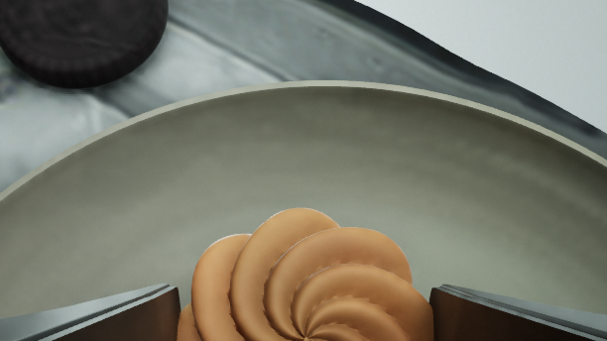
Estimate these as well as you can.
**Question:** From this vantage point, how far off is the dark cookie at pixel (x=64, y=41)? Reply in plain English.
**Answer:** The depth is 173 mm.

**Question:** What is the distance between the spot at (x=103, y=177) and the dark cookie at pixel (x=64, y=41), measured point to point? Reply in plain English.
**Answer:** Estimated: 40 mm.

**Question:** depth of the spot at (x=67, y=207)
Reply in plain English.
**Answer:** Estimated at 154 mm.

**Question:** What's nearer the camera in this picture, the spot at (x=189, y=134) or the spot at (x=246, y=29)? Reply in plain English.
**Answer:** That would be the spot at (x=189, y=134).

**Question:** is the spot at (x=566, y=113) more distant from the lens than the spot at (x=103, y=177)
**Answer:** yes

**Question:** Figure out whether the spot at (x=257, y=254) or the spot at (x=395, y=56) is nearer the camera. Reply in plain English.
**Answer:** The spot at (x=257, y=254) is nearer.

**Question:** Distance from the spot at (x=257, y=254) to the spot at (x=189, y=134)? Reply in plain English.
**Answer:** The distance is about 57 mm.

